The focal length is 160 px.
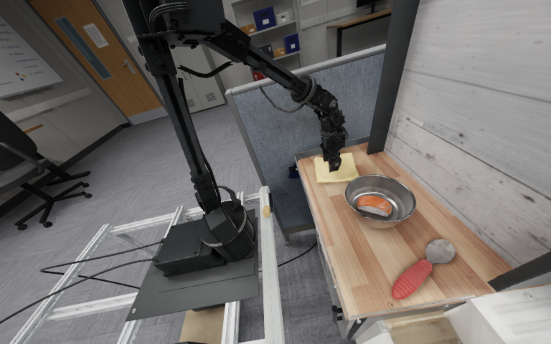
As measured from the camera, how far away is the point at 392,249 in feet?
0.940

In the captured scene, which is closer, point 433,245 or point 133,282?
point 433,245

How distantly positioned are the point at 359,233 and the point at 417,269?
0.301 feet

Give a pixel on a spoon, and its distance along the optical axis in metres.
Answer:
(402, 289), 0.238 metres

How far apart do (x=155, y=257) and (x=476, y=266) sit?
1.830 ft

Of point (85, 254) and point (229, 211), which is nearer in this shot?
point (229, 211)

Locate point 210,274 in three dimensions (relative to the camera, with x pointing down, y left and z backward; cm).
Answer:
(20.4, 12.9, -32.7)

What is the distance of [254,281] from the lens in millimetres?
302

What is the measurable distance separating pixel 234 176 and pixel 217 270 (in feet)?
4.077

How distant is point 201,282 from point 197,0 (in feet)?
1.341

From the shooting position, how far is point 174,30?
14.1 cm

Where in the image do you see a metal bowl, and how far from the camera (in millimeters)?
[380,186], 362 millimeters

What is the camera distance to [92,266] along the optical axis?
1.147 metres

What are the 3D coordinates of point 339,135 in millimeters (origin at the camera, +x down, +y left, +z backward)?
(-83, -148, -378)

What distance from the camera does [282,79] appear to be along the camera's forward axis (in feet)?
0.829

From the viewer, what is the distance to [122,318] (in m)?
0.859

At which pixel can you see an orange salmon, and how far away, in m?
[376,203], 0.325 m

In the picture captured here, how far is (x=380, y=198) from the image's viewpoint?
1.091 ft

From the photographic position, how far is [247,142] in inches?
20.13

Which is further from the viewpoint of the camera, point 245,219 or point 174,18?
point 245,219
